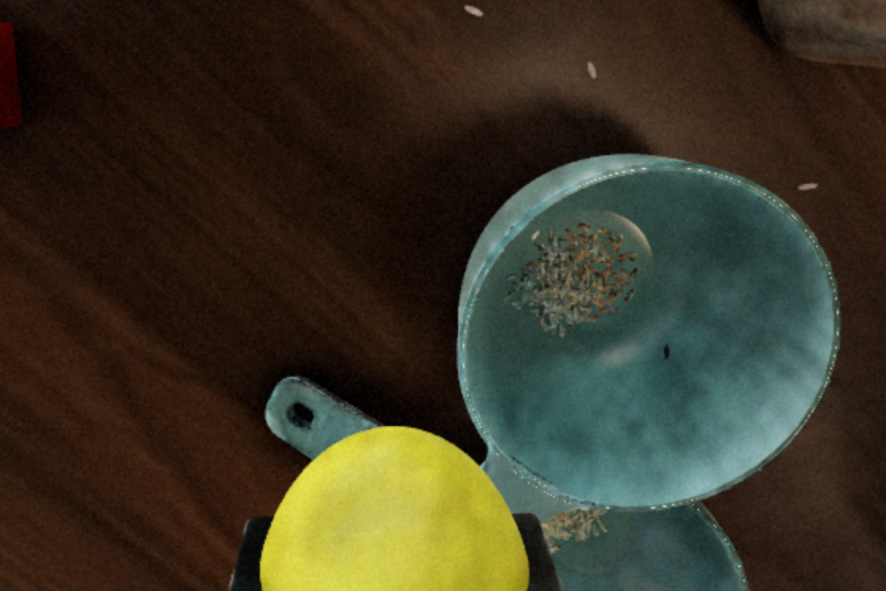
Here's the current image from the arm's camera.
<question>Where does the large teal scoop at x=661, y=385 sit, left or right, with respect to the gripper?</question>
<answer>From what I can see, right.</answer>
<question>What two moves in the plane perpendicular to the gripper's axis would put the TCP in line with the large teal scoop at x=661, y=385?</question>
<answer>The gripper should go 8.4 centimeters to the right and 1.1 centimeters down.</answer>
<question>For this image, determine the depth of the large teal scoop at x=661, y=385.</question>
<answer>About 21.7 centimeters.</answer>
